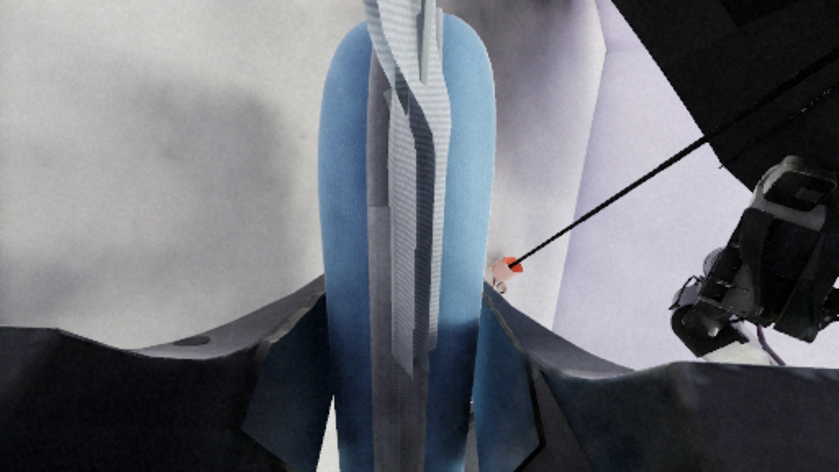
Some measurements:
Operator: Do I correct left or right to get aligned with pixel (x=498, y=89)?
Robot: Right
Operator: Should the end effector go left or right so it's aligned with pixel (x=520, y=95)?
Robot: Right
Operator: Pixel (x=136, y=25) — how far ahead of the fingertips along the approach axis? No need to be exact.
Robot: ~7 cm
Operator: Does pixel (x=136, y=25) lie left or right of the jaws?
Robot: Left
